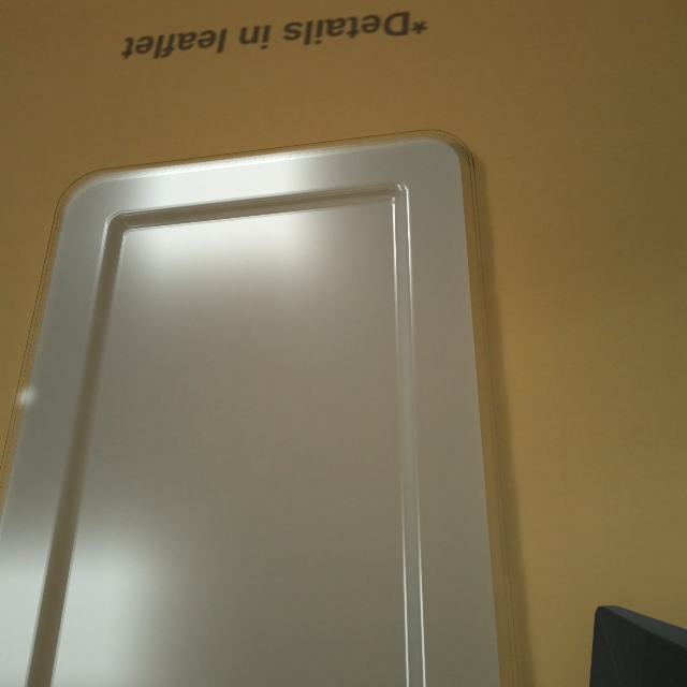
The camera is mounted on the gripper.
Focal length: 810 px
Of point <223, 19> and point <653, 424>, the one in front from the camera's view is point <653, 424>.
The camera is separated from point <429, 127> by 23.0 cm.
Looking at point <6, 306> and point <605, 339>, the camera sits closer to point <605, 339>.
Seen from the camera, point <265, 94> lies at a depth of 24.8 cm.
